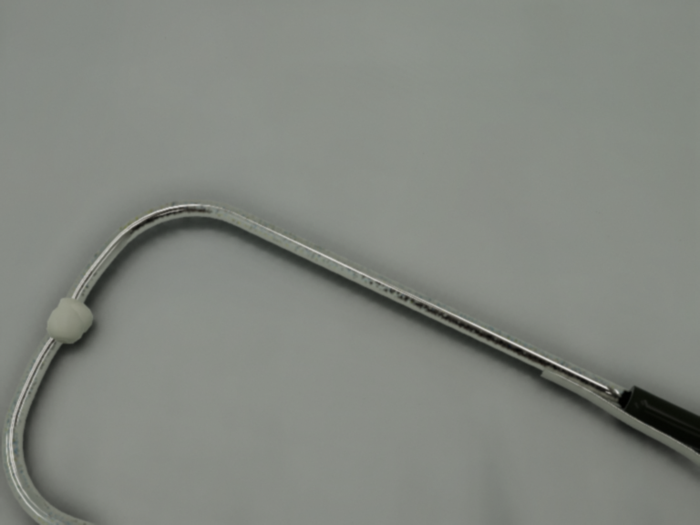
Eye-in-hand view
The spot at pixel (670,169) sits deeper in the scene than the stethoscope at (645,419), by 0.041 metres.
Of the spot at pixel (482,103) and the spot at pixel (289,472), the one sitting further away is the spot at pixel (482,103).
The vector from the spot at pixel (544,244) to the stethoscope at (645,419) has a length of 0.053 metres.
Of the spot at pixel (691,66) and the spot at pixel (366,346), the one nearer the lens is the spot at pixel (366,346).
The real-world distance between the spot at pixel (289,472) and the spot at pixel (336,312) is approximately 0.042 metres.
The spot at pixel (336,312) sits 0.196 metres from the camera.
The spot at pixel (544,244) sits 0.204 metres from the camera.
